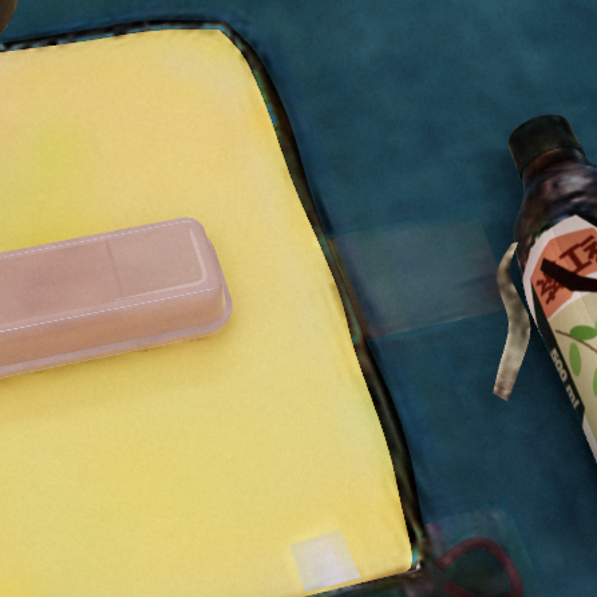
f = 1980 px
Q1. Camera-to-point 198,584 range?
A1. In this image, the depth of point 198,584 is roughly 77.5 centimetres.

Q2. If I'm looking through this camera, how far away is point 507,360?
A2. In camera coordinates, point 507,360 has a depth of 80.7 centimetres.

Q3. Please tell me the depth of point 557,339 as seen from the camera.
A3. From where the picture was taken, point 557,339 is about 82.4 centimetres away.

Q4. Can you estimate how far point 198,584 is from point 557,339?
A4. distance from point 557,339 to point 198,584 is roughly 17.9 centimetres

